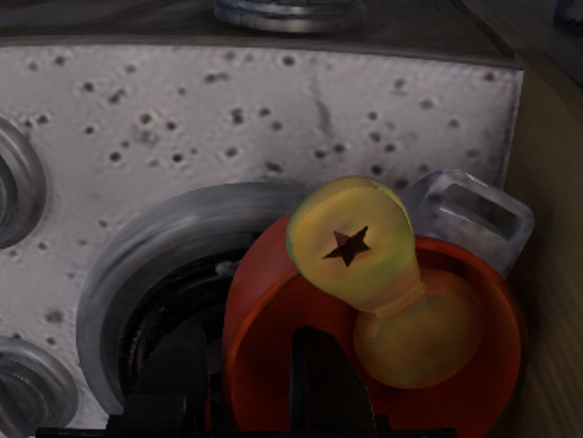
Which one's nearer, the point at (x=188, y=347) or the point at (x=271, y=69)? The point at (x=188, y=347).
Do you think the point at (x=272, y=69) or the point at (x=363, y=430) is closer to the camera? The point at (x=363, y=430).
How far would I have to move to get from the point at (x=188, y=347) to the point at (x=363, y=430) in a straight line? 52 mm.
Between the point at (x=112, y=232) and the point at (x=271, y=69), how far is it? 78 mm.
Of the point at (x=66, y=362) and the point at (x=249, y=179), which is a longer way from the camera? The point at (x=66, y=362).
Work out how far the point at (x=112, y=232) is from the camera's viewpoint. 233 mm.
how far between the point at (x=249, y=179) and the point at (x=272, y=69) 37 mm.
